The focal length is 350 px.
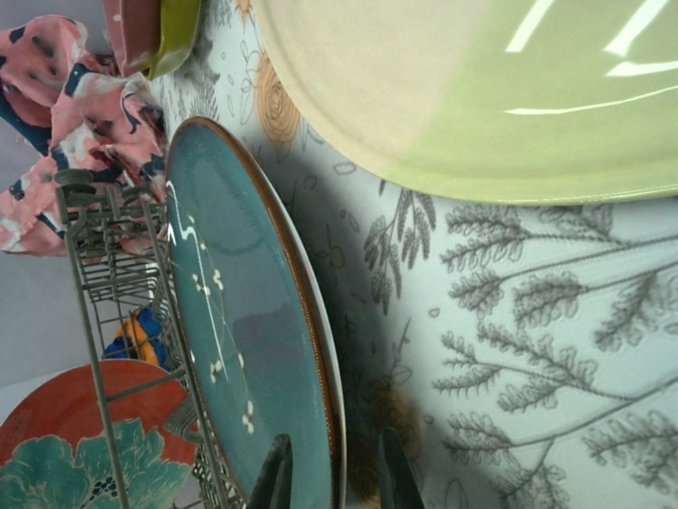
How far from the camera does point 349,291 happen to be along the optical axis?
138 millimetres

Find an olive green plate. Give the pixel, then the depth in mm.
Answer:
(179,39), 208 mm

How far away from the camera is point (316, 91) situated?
0.366ft

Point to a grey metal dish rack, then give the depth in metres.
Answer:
(193, 409), 0.355 metres

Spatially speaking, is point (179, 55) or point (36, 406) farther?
point (36, 406)

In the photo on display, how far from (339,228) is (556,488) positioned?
98 mm

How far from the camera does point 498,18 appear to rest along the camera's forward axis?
0.065 m

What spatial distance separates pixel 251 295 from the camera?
0.199 meters

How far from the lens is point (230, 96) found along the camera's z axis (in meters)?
0.198

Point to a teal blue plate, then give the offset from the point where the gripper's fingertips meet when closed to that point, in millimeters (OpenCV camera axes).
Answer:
(271, 330), offset (-34, -25, 75)

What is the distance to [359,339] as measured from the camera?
13.8 cm

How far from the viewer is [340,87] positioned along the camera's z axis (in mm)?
107

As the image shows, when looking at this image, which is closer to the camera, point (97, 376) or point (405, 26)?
point (405, 26)

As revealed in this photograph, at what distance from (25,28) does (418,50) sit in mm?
507

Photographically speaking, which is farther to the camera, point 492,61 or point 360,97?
point 360,97

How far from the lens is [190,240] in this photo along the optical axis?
0.244 metres

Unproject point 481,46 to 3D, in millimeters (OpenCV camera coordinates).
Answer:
(28, -41, 69)

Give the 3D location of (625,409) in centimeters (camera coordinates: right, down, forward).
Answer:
(5.6, 3.0, 6.8)

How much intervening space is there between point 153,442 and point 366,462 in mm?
437

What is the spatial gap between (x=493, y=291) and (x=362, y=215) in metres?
0.052
